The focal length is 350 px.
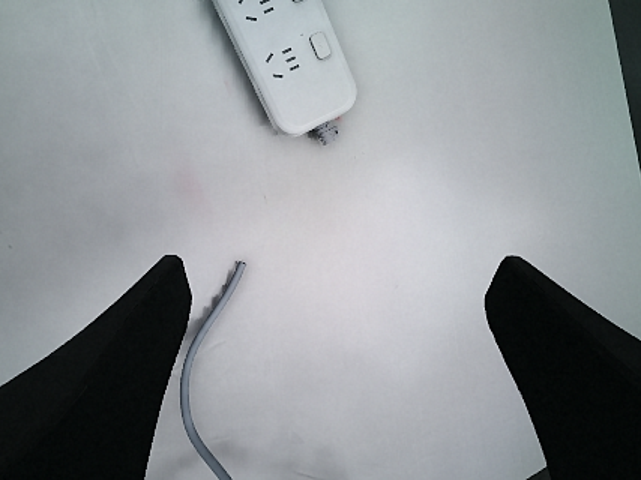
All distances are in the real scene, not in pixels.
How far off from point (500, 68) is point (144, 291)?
365mm

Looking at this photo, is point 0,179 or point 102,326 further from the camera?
point 0,179

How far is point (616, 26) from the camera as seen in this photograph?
820 millimetres

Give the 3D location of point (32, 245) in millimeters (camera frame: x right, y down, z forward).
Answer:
(-220, 4, 260)

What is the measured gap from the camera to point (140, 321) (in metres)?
0.082

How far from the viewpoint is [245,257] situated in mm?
300

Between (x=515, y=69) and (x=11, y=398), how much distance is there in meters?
0.409

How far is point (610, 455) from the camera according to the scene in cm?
7.2

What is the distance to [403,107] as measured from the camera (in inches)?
12.31

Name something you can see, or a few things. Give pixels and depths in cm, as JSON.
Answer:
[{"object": "grey power cord", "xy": [207, 459], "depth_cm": 25.7}, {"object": "white power strip", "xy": [284, 62], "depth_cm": 25.7}]

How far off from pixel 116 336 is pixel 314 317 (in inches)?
10.08

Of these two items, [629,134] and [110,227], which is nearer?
[110,227]

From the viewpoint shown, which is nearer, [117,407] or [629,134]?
[117,407]

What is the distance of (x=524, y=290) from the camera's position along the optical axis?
0.316 feet

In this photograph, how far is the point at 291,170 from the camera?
29.8 centimetres

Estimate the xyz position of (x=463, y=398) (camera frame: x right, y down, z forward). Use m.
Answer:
(0.153, 0.171, 0.379)

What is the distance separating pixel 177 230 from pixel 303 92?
149 millimetres

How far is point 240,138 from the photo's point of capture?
0.931 ft
